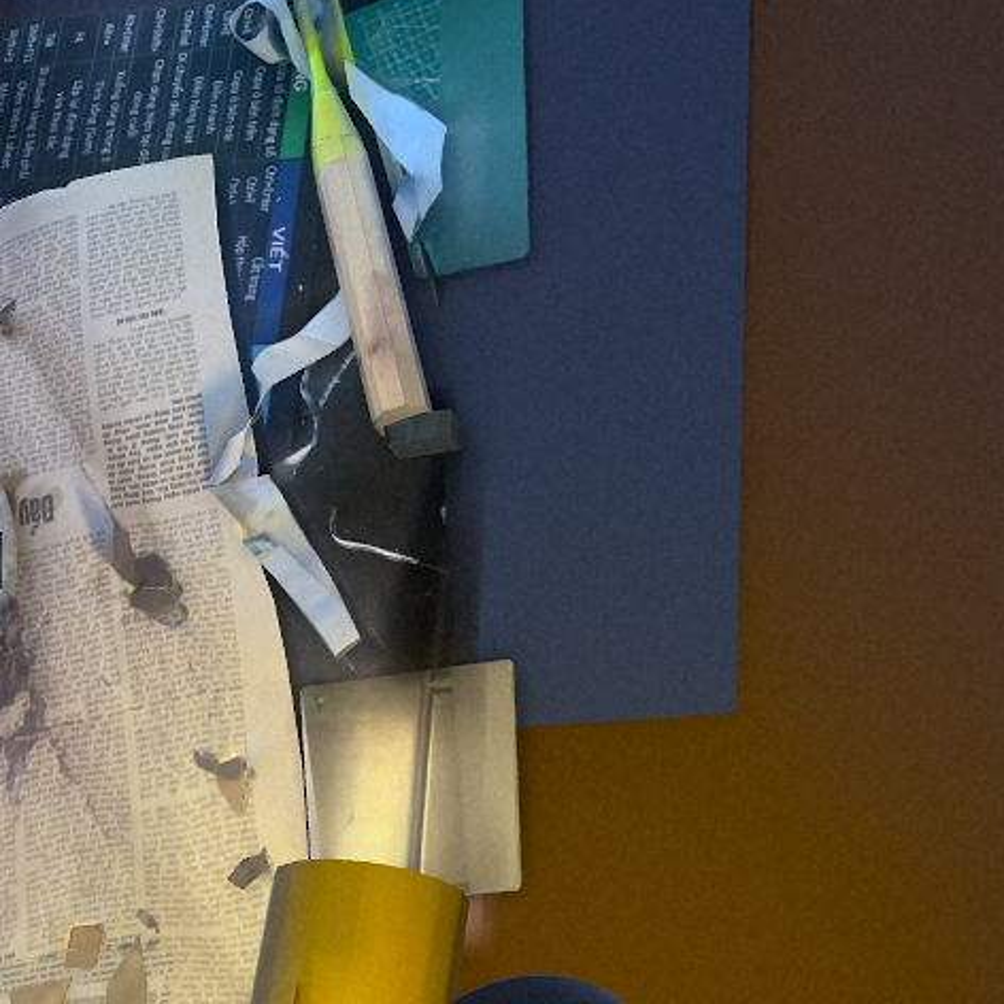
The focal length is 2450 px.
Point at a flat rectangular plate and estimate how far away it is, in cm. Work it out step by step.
Position in the image: (439, 734)
Endpoints: (306, 787), (516, 775)
Size in pixels = √((516 − 306)² + (787 − 775)²) = 210 px
Real size ≈ 10.2 cm
Distance from the camera = focal length × real size ÷ size in pixels = 2450 × 10.2 ÷ 210 = 119.0 cm
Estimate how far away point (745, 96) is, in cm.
127.0
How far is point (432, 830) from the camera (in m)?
1.12
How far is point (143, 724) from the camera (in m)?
1.17
